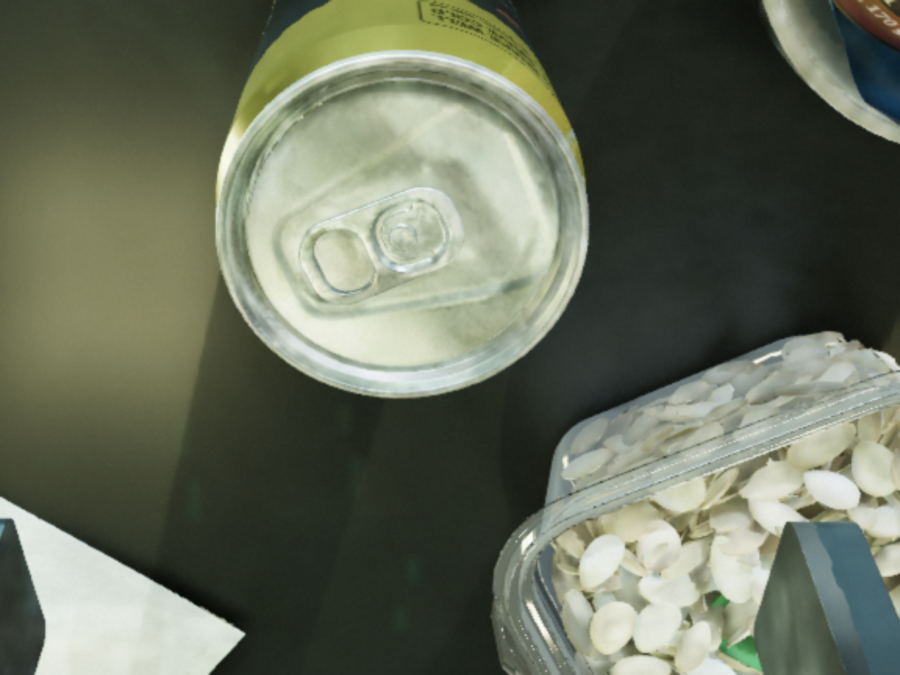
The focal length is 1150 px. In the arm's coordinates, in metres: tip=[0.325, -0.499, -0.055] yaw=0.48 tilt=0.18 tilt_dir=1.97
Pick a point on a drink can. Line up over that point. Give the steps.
Drink can: at (416, 175)
Spot straight below the gripper: (394, 333)
Error right in the image ~ 0.003 m
Error up in the image ~ 0.025 m
Image right, in the arm's axes = (cos(yaw), sin(yaw)) = (cos(0.48), sin(0.48)) = (0.887, 0.462)
Image up, in the arm's axes = (-sin(yaw), cos(yaw)) = (-0.462, 0.887)
Move = error right * image right + error up * image up = 0.003 * (0.887, 0.462) + 0.025 * (-0.462, 0.887) = (-0.009, 0.024) m
Goal = tip + move = (0.325, -0.499) + (-0.009, 0.024) = (0.316, -0.475) m
Length of the move = sqrt((-0.009)**2 + 0.024**2) = 0.026 m
Lined up before moving (within 0.02 m)? 0.026 >= 0.02, so no
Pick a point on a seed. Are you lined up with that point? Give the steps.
Seed: at (617, 632)
Spot straight below the gripper: (394, 333)
Error right in the image ~ 0.065 m
Error up in the image ~ -0.144 m
Image right, in the arm's axes = (cos(yaw), sin(yaw)) = (cos(0.48), sin(0.48)) = (0.887, 0.462)
Image up, in the arm's axes = (-sin(yaw), cos(yaw)) = (-0.462, 0.887)
Move = error right * image right + error up * image up = 0.065 * (0.887, 0.462) + (-0.144) * (-0.462, 0.887) = (0.124, -0.098) m
Goal = tip + move = (0.325, -0.499) + (0.124, -0.098) = (0.449, -0.597) m
Length of the move = sqrt(0.124**2 + (-0.098)**2) = 0.158 m
Lined up (within 0.02 m)? 0.158 >= 0.02, so no
